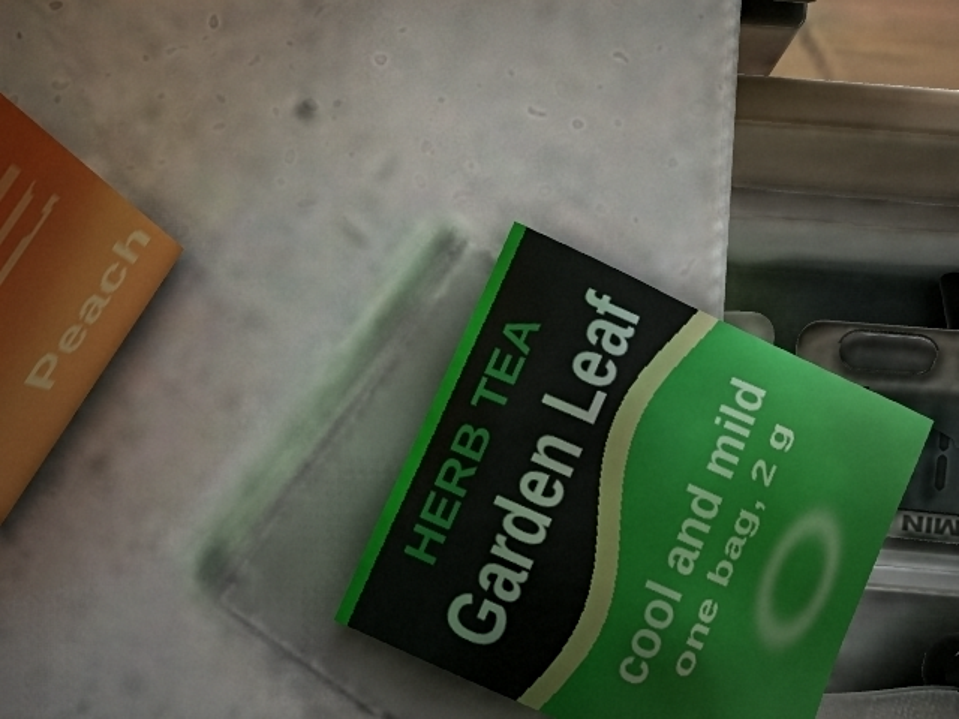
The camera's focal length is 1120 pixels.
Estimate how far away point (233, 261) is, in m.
0.18
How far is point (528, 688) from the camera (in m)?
0.17
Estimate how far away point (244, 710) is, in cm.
16.9
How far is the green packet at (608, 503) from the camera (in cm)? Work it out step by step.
Actual size ≈ 7.1 cm
Endpoints: (425, 420), (853, 615)
Size in pixels = sqrt((853 - 425)^2 + (615 - 420)^2) = 470 px
Distance = focal length * actual size / size in pixels = 1120 * 7.1 / 470 = 16.9 cm
